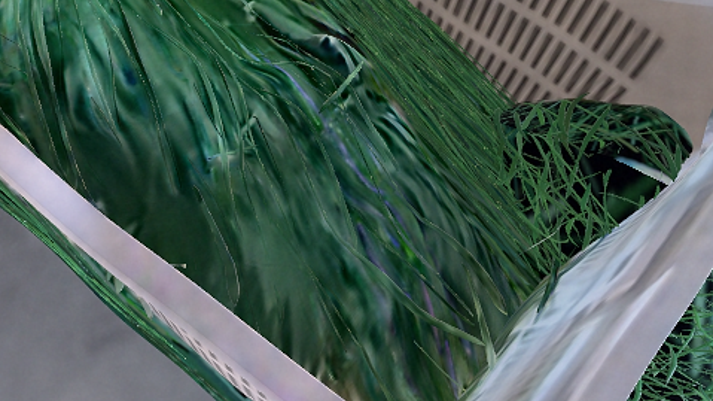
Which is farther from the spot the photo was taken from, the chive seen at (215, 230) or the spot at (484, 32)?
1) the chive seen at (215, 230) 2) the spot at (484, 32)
2)
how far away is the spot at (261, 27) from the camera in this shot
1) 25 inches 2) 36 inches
1)
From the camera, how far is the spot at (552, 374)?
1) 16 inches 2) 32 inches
1)
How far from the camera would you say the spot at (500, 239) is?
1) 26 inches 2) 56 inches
1)
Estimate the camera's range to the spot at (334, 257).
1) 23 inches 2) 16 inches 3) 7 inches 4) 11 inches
1)
